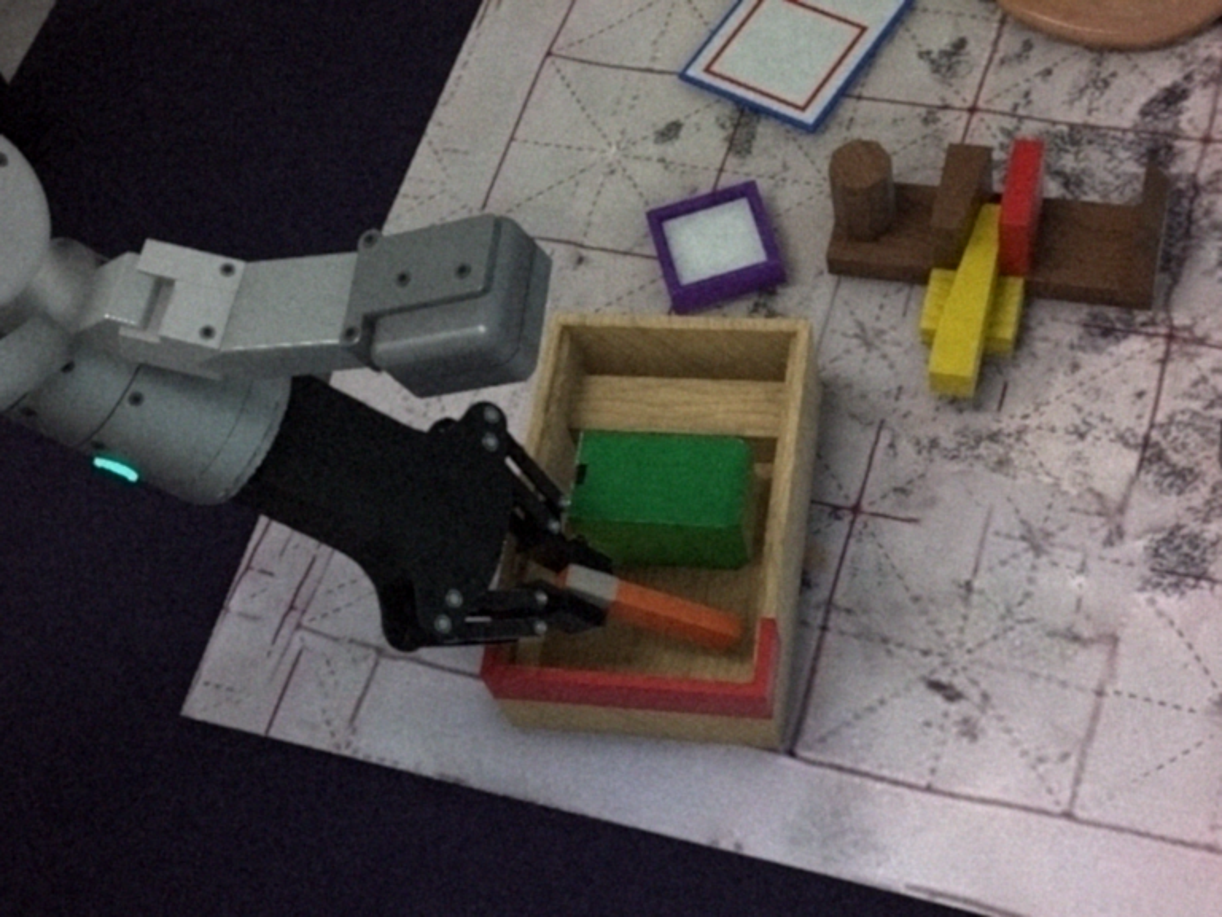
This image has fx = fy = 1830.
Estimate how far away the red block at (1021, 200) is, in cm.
73.2
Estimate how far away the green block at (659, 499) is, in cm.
71.1
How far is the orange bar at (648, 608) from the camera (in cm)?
67.3
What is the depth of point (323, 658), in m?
0.734
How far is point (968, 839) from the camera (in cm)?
65.0
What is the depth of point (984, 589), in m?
0.696
